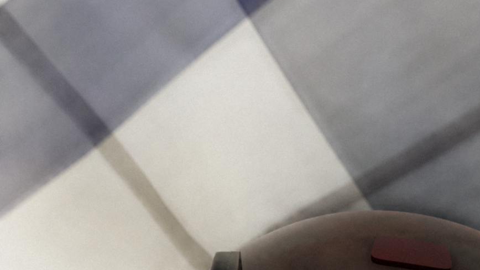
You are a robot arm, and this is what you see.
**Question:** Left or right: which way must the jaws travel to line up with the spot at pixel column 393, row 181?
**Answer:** Right

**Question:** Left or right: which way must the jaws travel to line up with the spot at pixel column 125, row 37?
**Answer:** Left

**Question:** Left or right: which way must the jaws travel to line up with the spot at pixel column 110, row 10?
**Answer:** Left

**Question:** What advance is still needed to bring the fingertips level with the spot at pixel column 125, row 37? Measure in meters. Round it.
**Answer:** ~0.07 m

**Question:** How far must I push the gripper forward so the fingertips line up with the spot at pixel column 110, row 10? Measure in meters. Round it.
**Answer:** ~0.07 m

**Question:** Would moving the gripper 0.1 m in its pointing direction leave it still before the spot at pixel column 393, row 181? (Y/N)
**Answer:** N

